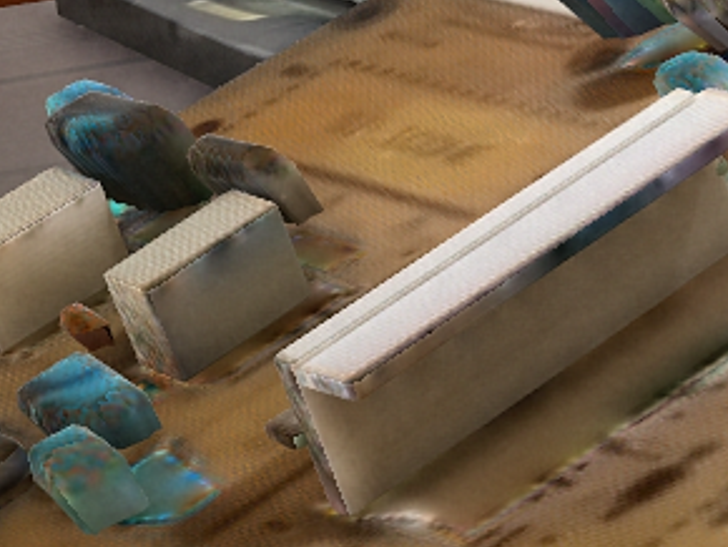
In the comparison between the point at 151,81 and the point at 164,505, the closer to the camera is the point at 164,505.
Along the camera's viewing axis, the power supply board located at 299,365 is 37.7 centimetres out.
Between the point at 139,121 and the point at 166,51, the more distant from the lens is the point at 166,51.
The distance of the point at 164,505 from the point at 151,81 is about 23.2 centimetres.
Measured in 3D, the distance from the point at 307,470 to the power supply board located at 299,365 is 2.0 centimetres.
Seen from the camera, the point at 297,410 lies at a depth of 38.0 centimetres.
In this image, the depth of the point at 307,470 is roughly 39.4 centimetres.
